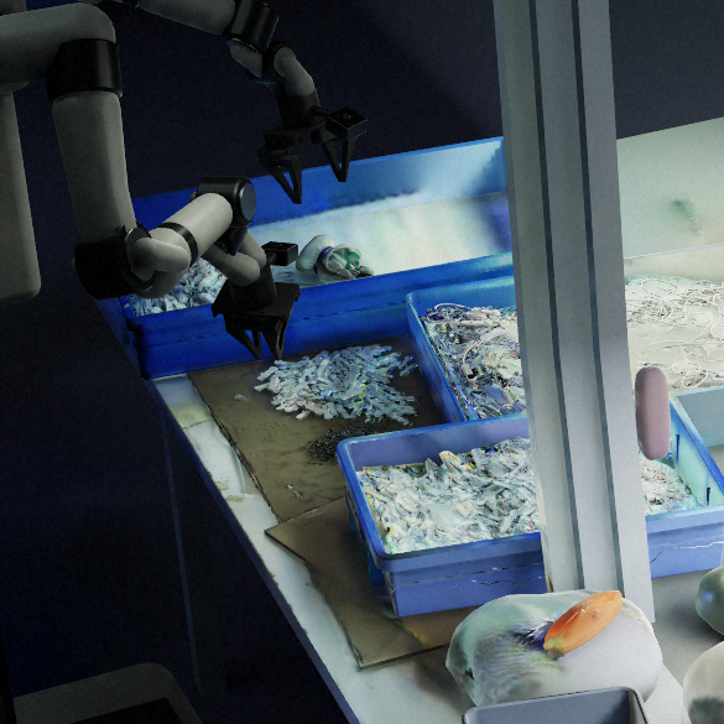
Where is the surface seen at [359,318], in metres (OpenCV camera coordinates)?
(-0.003, -0.058, 4.263)

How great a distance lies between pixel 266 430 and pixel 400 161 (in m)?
0.663

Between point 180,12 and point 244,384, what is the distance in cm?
50.8

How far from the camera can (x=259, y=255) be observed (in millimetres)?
4058

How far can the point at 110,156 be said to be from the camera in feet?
12.209

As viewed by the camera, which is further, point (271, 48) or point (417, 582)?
point (271, 48)

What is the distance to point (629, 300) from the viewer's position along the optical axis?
4172 mm

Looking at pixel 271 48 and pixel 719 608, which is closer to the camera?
pixel 719 608

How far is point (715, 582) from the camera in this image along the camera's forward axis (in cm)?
354.3

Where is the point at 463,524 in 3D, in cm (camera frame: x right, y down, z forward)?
(11.8, 18.8, 372.8)

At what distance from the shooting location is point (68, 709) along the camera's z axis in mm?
4516

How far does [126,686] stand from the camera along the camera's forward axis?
4.557 meters

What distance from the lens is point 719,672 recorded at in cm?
324.5

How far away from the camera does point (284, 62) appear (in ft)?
14.111

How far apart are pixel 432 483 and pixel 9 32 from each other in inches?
28.60

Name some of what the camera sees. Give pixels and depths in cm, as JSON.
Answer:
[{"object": "brown cardboard sheet", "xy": [244, 420], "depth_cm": 411.3}, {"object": "blue bin", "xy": [425, 589], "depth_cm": 362.4}]

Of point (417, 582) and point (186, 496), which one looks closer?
point (417, 582)

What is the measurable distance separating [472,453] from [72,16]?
0.703 metres
